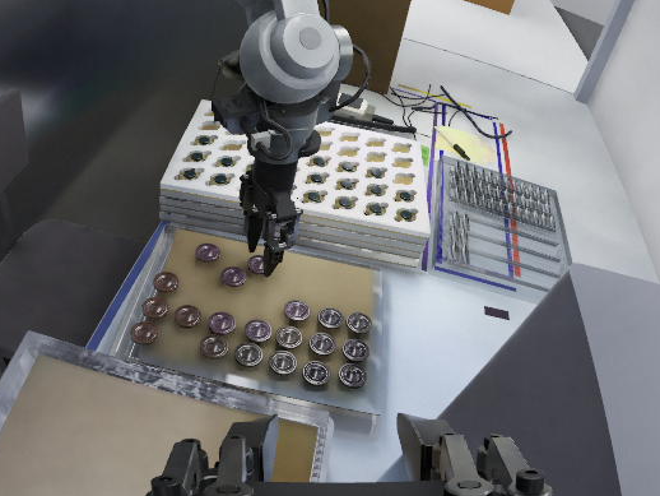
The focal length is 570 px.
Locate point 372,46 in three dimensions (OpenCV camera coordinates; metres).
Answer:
(0.094, -0.448, 1.207)

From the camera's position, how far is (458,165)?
3.435 feet

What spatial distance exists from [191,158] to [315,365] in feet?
1.274

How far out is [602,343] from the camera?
269mm

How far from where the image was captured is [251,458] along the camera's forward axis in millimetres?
156

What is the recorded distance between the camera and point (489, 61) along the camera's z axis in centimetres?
161.5

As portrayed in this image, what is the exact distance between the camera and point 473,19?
1.921 metres

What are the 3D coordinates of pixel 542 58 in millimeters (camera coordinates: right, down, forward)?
(725, -656, 1784)

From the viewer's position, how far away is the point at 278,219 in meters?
0.625

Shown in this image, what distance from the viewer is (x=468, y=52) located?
5.341ft

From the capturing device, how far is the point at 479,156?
1151 mm

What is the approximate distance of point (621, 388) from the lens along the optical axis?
249 mm

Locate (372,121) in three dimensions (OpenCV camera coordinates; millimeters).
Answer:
(86, -256, 1131)

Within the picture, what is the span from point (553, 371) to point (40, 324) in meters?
0.953

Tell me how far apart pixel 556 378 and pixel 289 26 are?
0.368 meters
